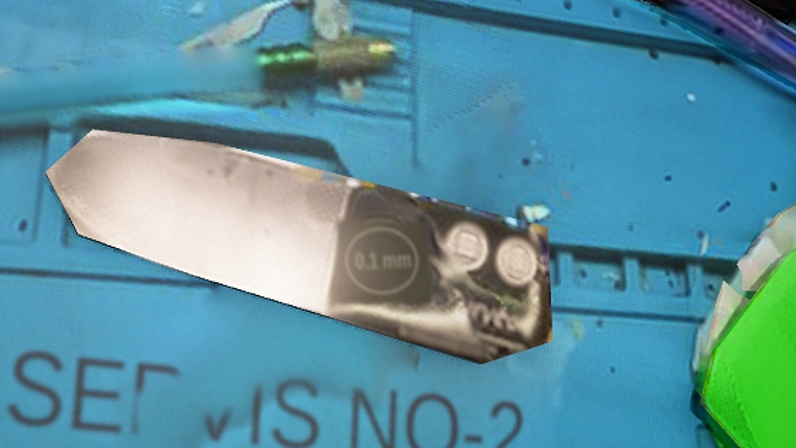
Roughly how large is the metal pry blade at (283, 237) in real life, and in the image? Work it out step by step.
Physical size ~ 12.1 cm
Endpoints: (47, 178), (550, 305)
Size in the image = sqrt((550 - 47)**2 + (305 - 178)**2) = 519 px
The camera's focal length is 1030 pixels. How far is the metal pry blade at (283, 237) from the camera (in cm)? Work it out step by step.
Depth = focal length * physical size / size in the image = 1030 * 12.1 / 519 = 24.0 cm
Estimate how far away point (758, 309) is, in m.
0.26
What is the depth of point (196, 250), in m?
0.23
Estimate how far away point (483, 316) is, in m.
0.24
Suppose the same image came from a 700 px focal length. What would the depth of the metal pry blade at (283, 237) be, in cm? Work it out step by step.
Depth = focal length * physical size / size in the image = 700 * 12.1 / 519 = 16.3 cm
